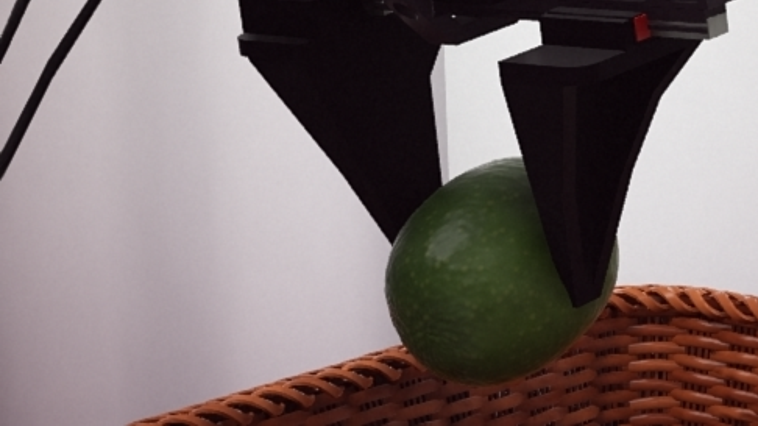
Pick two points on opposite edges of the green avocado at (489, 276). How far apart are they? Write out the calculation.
True size: about 5.6 cm
Endpoints: (413, 213), (573, 344)
Apparent size = sqrt((573 - 413)^2 + (344 - 213)^2) = 207 px
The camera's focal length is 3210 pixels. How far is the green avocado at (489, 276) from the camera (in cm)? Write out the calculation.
Depth = focal length * true size / apparent size = 3210 * 5.6 / 207 = 86.8 cm
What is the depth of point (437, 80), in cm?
220.5
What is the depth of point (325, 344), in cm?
217.0
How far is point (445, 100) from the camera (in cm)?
221.2
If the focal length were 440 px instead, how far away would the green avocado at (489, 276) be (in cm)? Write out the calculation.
Depth = focal length * true size / apparent size = 440 * 5.6 / 207 = 11.9 cm
